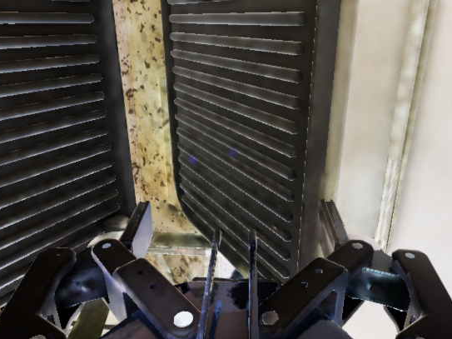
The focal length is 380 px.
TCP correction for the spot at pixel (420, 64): Right 143 millimetres and up 61 millimetres
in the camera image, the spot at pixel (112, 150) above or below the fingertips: Above
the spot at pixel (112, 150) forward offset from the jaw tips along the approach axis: 155 millimetres
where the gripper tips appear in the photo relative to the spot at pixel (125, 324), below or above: Above
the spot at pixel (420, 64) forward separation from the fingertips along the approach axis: 121 millimetres
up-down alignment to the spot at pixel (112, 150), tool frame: Down 22 millimetres
